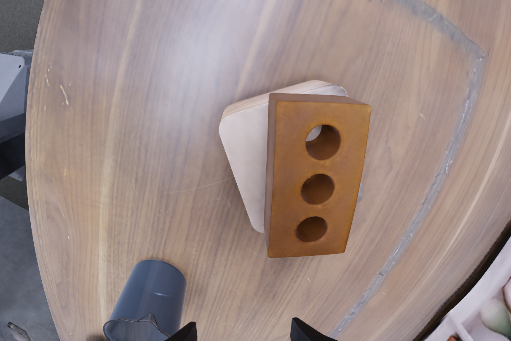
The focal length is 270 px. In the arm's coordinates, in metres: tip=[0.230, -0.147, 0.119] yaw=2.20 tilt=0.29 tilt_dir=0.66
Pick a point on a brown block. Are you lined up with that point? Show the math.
Brown block: at (299, 212)
Spot straight below the gripper: (241, 205)
Gap right in the image ≈ 0.033 m
Gap up in the image ≈ 0.047 m, ignoring height (the point only appears below the landing spot because of the viewpoint)
Image right, in the arm's axes = (cos(yaw), sin(yaw)) = (cos(2.20), sin(2.20)) = (-0.589, 0.808)
Image up, in the arm's axes = (-sin(yaw), cos(yaw)) = (-0.808, -0.589)
Move = gap right × image right + gap up × image up = 0.033 × (-0.589, 0.808) + 0.047 × (-0.808, -0.589) = (-0.057, -0.001) m
Goal = tip + move = (0.230, -0.147) + (-0.057, -0.001) = (0.173, -0.148) m
Distance to move = √((-0.057)² + (-0.001)²) = 0.057 m
Lined up (within 0.02 m)? 0.057 ≥ 0.02, so no
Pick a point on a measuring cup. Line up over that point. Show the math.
Measuring cup: at (144, 300)
Spot straight below the gripper: (241, 205)
Gap right in the image ≈ -0.091 m
Gap up in the image ≈ -0.070 m
Image right, in the arm's axes = (cos(yaw), sin(yaw)) = (cos(2.20), sin(2.20)) = (-0.589, 0.808)
Image up, in the arm's axes = (-sin(yaw), cos(yaw)) = (-0.808, -0.589)
Move = gap right × image right + gap up × image up = -0.091 × (-0.589, 0.808) + (-0.070) × (-0.808, -0.589) = (0.110, -0.032) m
Goal = tip + move = (0.230, -0.147) + (0.110, -0.032) = (0.340, -0.179) m
Distance to move = √(0.110² + (-0.032)²) = 0.115 m
Already lined up (within 0.02 m)? 0.115 ≥ 0.02, so no
